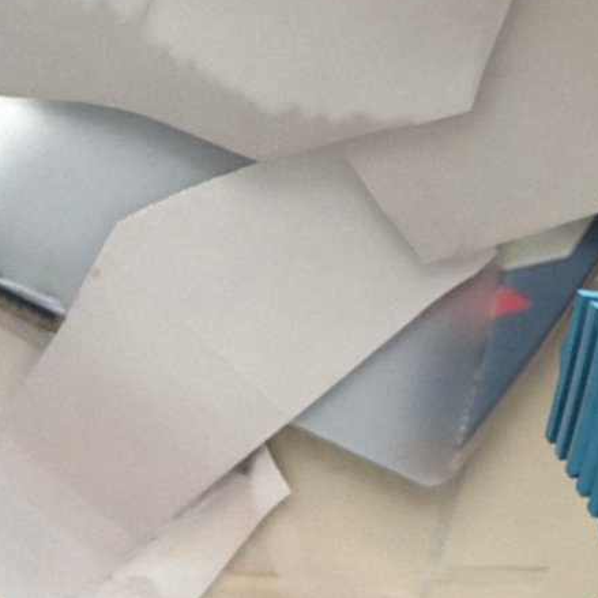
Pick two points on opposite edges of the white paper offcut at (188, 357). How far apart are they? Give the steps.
Real size ≈ 7.0 cm
Edges: (100, 249), (259, 445)
Size in the image = sqrt((259 - 100)^2 + (445 - 249)^2) = 252 px
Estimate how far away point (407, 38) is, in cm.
13.5
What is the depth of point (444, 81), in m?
0.139
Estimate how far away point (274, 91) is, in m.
0.149
